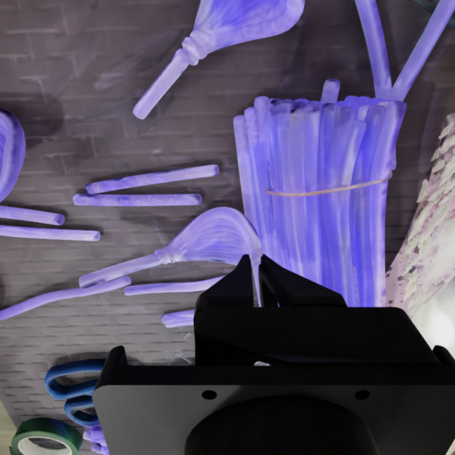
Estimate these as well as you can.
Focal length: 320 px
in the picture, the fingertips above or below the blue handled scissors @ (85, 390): above
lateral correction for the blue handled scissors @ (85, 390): left
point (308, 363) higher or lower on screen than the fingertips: lower
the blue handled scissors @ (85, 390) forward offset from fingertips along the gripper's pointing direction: 16 millimeters
